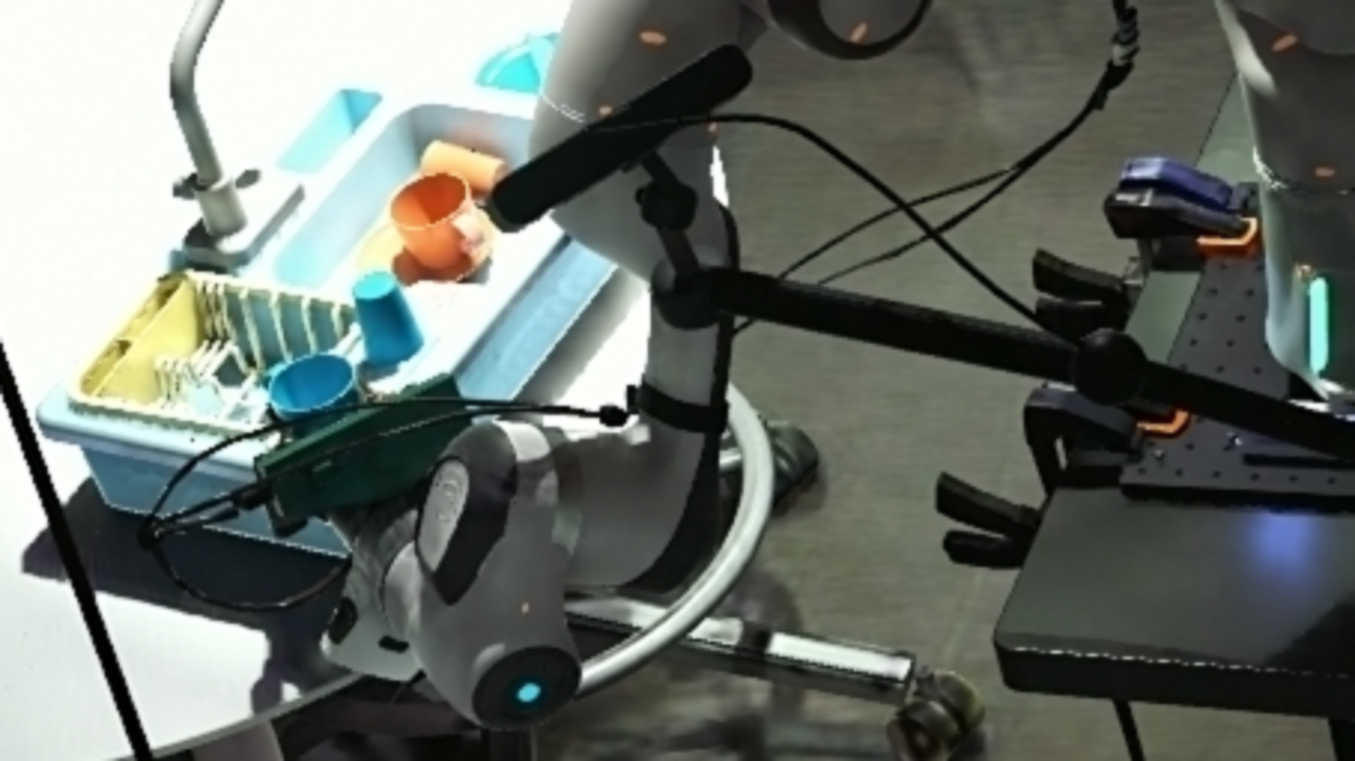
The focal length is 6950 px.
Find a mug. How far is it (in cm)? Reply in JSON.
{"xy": [440, 228], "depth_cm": 467.3}
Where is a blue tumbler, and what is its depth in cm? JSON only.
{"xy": [377, 296], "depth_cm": 450.5}
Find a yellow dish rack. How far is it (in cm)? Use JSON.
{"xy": [171, 329], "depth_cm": 464.8}
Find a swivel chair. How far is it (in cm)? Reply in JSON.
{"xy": [643, 628], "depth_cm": 584.1}
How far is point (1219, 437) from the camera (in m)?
4.47
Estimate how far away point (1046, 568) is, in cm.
444.0
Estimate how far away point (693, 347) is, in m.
4.22
